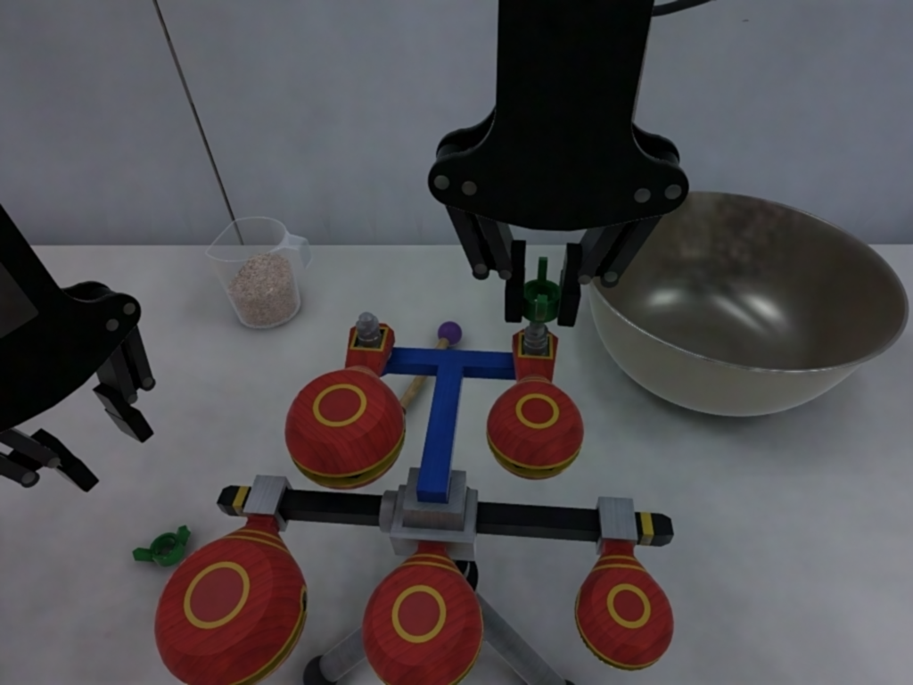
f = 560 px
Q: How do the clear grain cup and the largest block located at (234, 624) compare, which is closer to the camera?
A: largest block
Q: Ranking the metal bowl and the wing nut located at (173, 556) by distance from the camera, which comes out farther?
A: metal bowl
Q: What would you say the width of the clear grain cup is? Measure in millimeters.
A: 85
